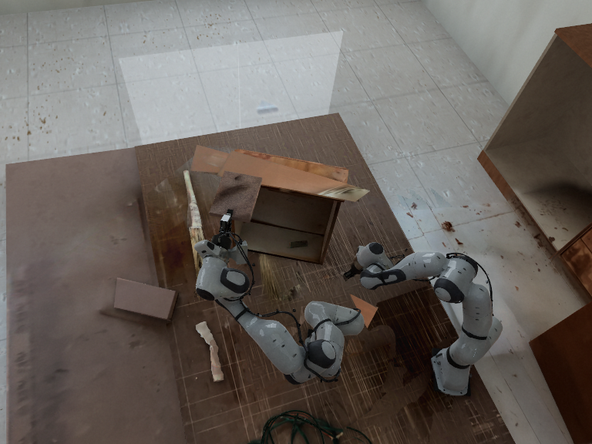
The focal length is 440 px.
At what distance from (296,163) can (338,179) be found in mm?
206

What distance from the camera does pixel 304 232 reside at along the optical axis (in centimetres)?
252.0

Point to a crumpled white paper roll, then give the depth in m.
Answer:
[214, 358], 2.085 m

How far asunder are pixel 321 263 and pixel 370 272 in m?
0.46

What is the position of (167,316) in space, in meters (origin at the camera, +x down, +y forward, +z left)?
(0.462, 2.176, 0.628)

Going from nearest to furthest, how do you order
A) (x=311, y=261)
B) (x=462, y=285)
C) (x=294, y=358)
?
(x=294, y=358)
(x=462, y=285)
(x=311, y=261)

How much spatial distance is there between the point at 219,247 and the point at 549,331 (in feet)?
5.68

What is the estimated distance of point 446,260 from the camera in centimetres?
178.5

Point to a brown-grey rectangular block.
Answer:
(162, 304)

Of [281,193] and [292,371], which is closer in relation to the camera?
[292,371]

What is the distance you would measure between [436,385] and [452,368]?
0.12 m

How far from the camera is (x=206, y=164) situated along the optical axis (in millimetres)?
1974

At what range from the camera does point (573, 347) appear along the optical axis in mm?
2075

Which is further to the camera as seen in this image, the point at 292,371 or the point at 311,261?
the point at 311,261

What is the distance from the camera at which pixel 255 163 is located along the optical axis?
1997 millimetres

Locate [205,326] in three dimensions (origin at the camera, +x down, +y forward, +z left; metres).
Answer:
(0.508, 2.161, 0.440)

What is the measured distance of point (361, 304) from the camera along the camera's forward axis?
231.5cm

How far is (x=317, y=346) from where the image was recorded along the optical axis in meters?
1.54

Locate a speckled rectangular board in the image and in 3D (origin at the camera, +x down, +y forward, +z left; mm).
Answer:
[245, 197], at (-95, 1745, 198)

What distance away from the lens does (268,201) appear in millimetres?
2336
